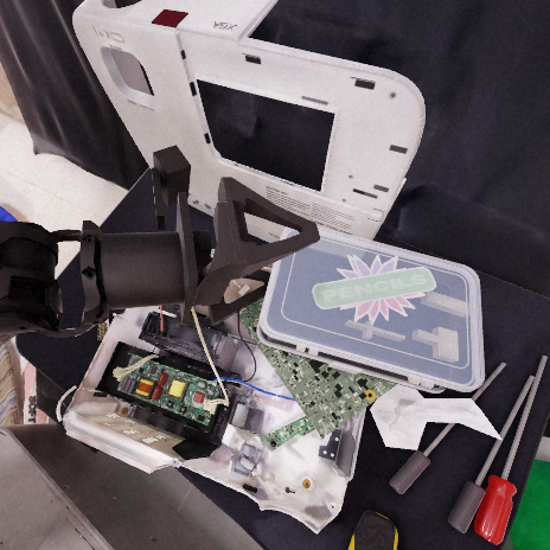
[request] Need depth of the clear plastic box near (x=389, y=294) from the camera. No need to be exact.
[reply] Around 25 cm.
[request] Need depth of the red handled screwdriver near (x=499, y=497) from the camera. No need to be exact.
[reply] Around 29 cm.
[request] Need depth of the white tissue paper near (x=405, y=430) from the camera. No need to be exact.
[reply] Around 33 cm.
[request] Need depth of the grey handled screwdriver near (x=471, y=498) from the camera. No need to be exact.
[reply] Around 29 cm.
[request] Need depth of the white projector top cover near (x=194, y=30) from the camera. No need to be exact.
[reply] Around 22 cm.
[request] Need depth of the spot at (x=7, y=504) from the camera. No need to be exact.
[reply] Around 31 cm.
